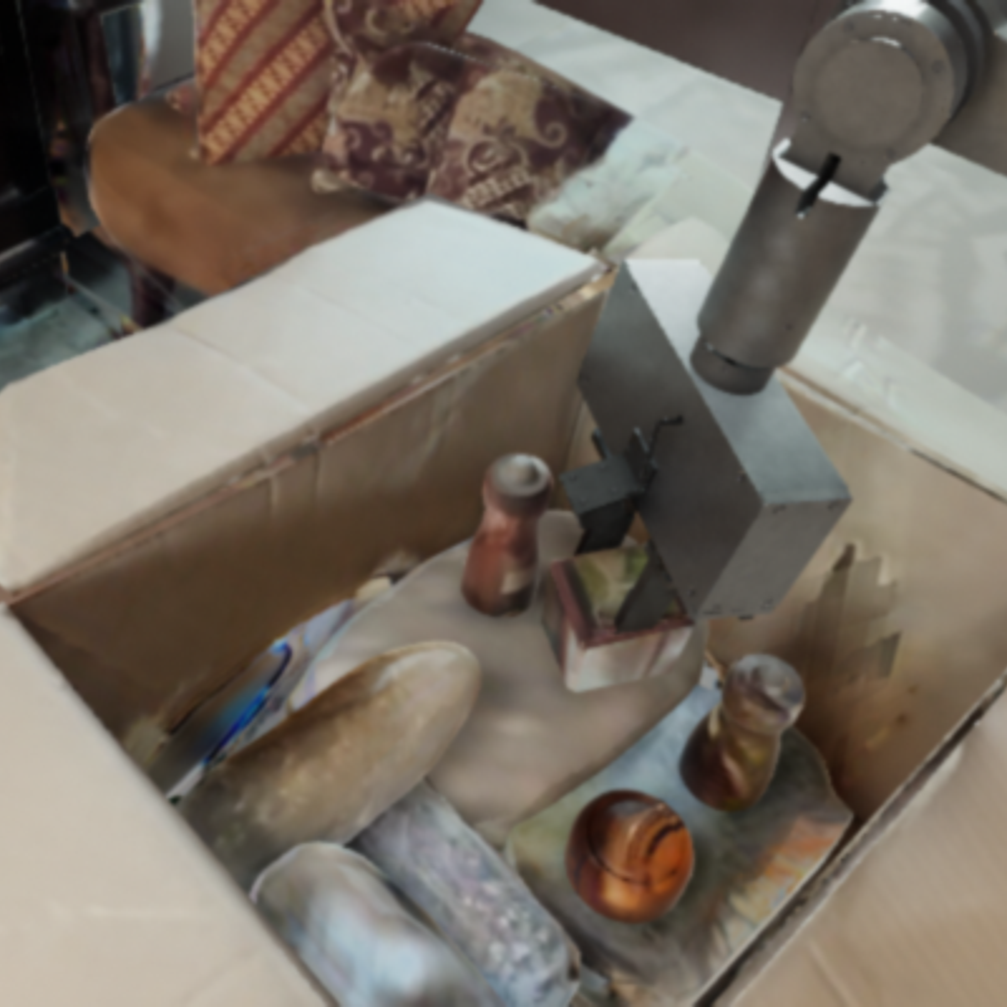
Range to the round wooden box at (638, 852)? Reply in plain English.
From the lens, the round wooden box at (638, 852) is about 617 mm away.
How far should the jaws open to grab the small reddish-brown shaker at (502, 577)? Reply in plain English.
The small reddish-brown shaker at (502, 577) is roughly 46 mm across.
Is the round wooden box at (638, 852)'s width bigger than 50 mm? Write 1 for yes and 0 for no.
1
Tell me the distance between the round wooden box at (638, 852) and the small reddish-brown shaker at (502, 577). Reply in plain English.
distance from the round wooden box at (638, 852) to the small reddish-brown shaker at (502, 577) is roughly 179 mm
